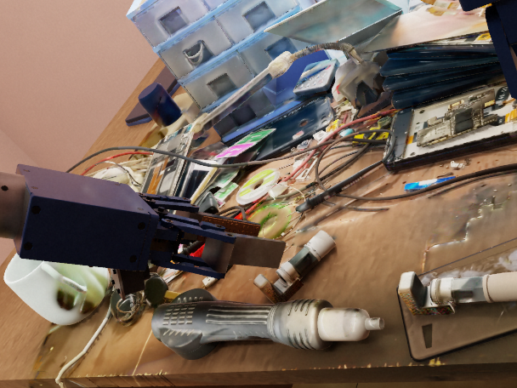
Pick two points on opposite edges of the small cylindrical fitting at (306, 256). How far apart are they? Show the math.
Real span ≈ 7.4 cm
Opposite edges: (265, 295), (329, 236)
Span in the image = √((329 − 265)² + (295 − 236)²) = 87 px
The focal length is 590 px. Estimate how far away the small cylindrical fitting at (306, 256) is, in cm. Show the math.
Depth = focal length × real span / span in the image = 590 × 7.4 / 87 = 50.2 cm
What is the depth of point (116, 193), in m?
0.408
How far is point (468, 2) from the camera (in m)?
0.173
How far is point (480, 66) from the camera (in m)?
0.505
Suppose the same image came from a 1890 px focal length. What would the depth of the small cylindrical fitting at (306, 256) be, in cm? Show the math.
Depth = focal length × real span / span in the image = 1890 × 7.4 / 87 = 160.8 cm
